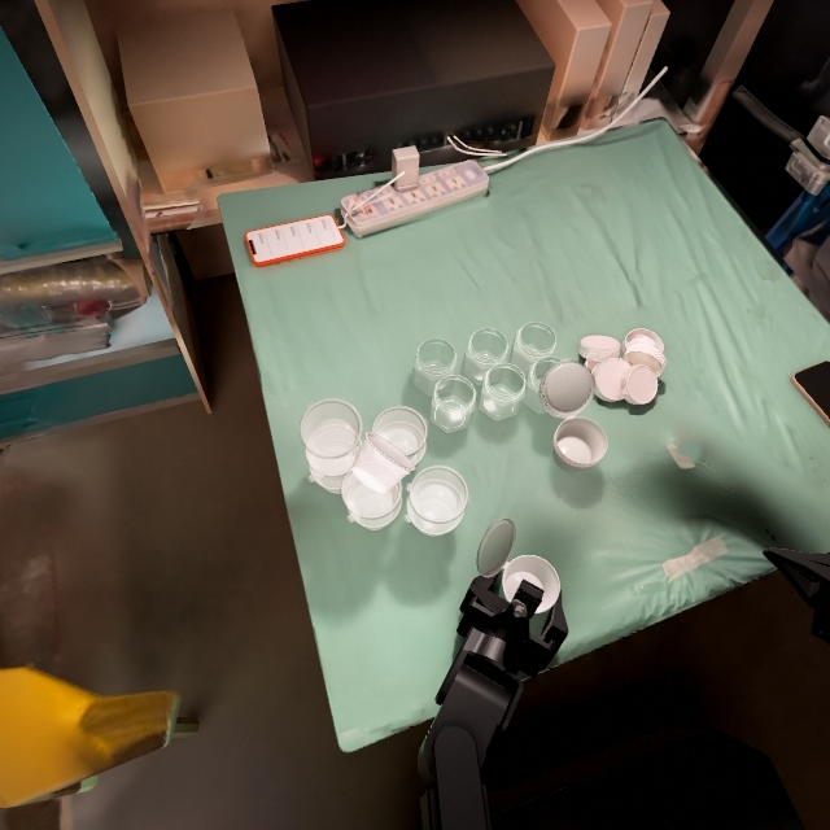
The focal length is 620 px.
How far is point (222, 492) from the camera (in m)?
1.408
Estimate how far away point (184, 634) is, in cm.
126.8
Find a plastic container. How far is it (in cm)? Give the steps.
Location: (379, 455)
Opposite edges: (360, 449), (399, 481)
Span in the image = √((399 − 360)² + (481 − 449)²) = 50 px
Actual span ≈ 5.7 cm
Distance = focal length × actual span ÷ span in the image = 620 × 5.7 ÷ 50 = 70.7 cm
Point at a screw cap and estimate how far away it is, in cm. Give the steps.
Location: (637, 387)
Opposite edges: (638, 364), (638, 404)
Span in the image = 404 − 364 = 40 px
Actual span ≈ 5.6 cm
Distance = focal length × actual span ÷ span in the image = 620 × 5.6 ÷ 40 = 86.8 cm
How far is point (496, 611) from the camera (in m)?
0.690
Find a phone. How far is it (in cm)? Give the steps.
Location: (280, 240)
Opposite edges: (249, 250), (339, 228)
Span in the image = √((339 − 249)² + (250 − 228)²) = 93 px
Actual span ≈ 15.1 cm
Distance = focal length × actual span ÷ span in the image = 620 × 15.1 ÷ 93 = 100.7 cm
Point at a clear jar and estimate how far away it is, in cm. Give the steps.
Location: (502, 384)
Opposite edges: (497, 420), (507, 363)
Span in the image = √((507 − 497)² + (420 − 363)²) = 58 px
Actual span ≈ 8.0 cm
Distance = focal length × actual span ÷ span in the image = 620 × 8.0 ÷ 58 = 85.5 cm
